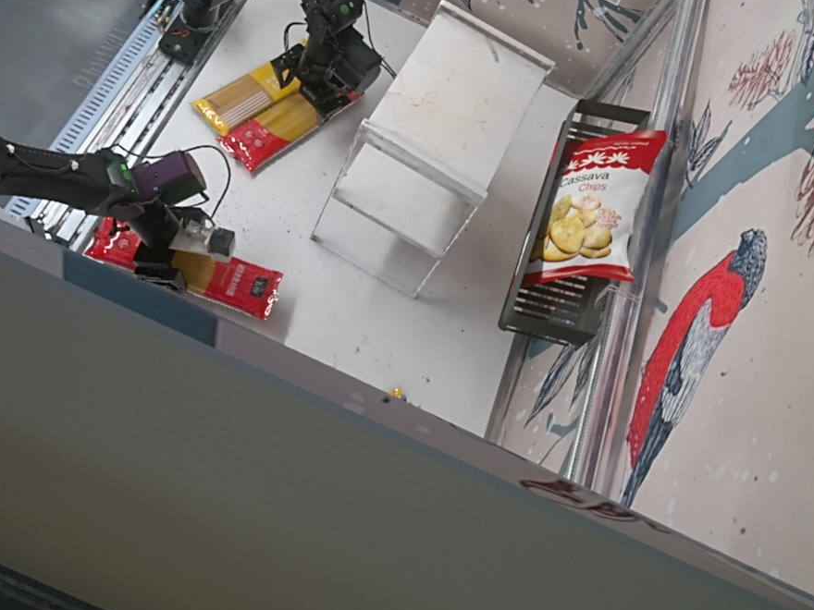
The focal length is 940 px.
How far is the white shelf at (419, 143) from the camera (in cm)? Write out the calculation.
Actual size ≈ 19.5 cm
Edges: (370, 116), (489, 183)
Size in the image = √((489 − 370)² + (183 − 116)²) = 137 px
Distance = focal length × actual size ÷ size in the image = 940 × 19.5 ÷ 137 = 133.8 cm
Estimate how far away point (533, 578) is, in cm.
56.3
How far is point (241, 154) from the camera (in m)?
1.625
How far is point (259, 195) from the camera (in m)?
1.613
